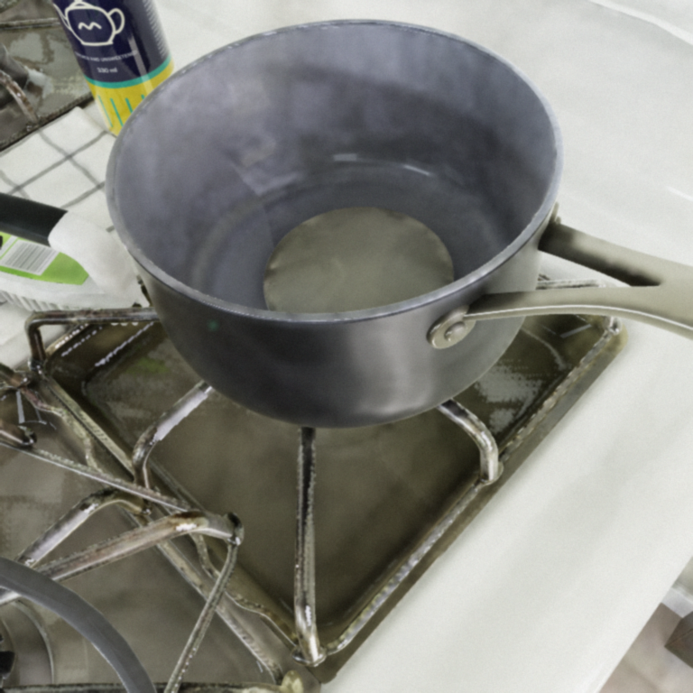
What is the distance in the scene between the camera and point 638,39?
0.317m

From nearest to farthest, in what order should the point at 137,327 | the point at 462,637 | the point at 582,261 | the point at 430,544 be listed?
the point at 582,261 → the point at 462,637 → the point at 430,544 → the point at 137,327

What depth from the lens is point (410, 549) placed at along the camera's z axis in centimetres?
29.5

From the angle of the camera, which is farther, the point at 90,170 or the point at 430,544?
the point at 90,170

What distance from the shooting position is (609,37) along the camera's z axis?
32.6 centimetres

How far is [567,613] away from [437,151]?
214 mm

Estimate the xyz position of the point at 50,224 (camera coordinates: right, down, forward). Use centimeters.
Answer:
(-13.6, -5.6, 30.6)

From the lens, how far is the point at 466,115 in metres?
0.298

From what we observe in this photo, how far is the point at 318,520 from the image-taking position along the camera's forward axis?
309 millimetres

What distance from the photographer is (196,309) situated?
210 mm

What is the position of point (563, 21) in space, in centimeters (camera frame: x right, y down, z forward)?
(11.0, -16.5, 33.8)

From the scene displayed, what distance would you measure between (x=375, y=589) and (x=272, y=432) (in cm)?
9.3

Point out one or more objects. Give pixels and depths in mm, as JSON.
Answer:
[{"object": "pot", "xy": [320, 125], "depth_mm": 331}, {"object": "grate", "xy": [114, 550], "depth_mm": 212}]

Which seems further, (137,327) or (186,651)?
(137,327)

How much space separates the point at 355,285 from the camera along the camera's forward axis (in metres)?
0.296

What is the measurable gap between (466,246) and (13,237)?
0.782 ft

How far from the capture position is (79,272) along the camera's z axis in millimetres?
337

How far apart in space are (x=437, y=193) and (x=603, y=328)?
10.6 cm
